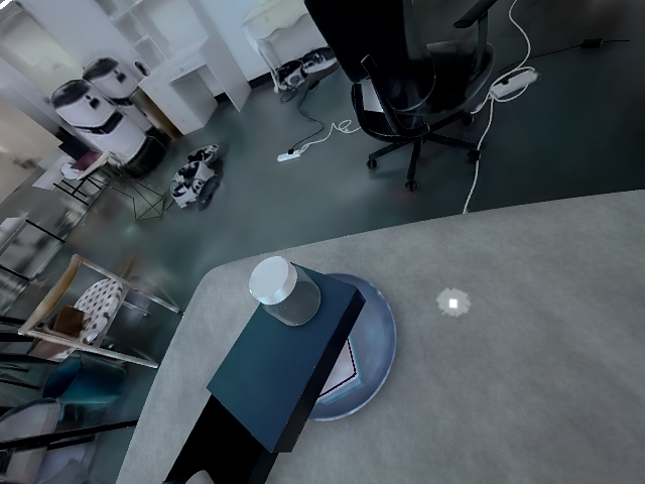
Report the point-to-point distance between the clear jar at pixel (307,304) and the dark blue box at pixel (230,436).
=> ~9.8 inches
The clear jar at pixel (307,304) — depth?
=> ~15.8 inches
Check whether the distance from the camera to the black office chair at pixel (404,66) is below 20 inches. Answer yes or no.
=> No
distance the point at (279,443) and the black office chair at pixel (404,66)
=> ~49.0 inches
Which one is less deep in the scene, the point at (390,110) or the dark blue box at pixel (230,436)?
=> The dark blue box at pixel (230,436)
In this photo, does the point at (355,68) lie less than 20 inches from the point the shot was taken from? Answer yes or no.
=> No
